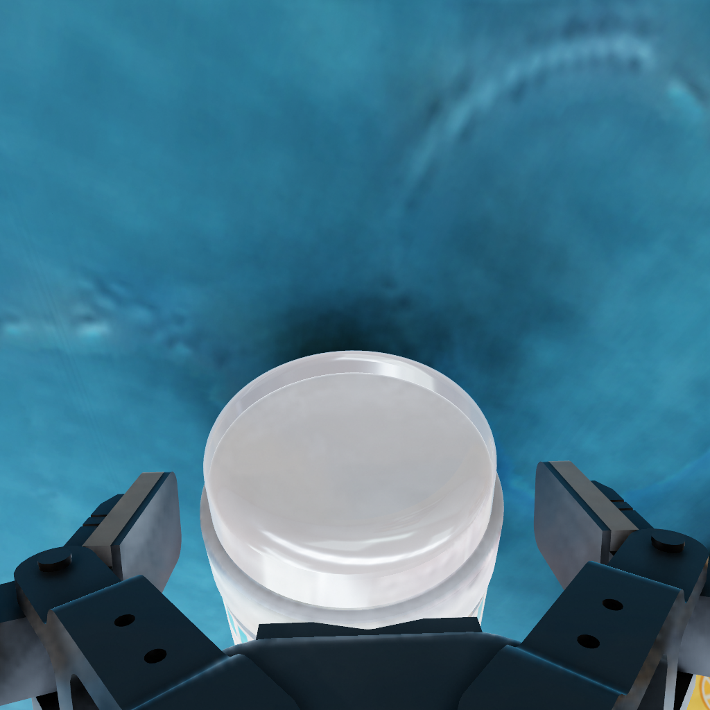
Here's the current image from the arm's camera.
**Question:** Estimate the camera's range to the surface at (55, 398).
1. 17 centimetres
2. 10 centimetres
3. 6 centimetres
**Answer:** 1.

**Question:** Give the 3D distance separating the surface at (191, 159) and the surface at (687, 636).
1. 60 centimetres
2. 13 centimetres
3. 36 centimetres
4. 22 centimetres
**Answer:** 2.

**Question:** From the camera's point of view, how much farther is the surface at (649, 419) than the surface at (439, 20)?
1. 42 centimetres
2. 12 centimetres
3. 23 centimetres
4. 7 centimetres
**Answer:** 4.

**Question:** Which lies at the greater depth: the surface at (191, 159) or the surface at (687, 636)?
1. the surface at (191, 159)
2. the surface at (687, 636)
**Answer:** 1.

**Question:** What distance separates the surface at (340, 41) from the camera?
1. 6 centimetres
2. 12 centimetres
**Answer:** 2.

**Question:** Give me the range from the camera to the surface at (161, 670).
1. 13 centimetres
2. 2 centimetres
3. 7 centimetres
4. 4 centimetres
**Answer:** 3.

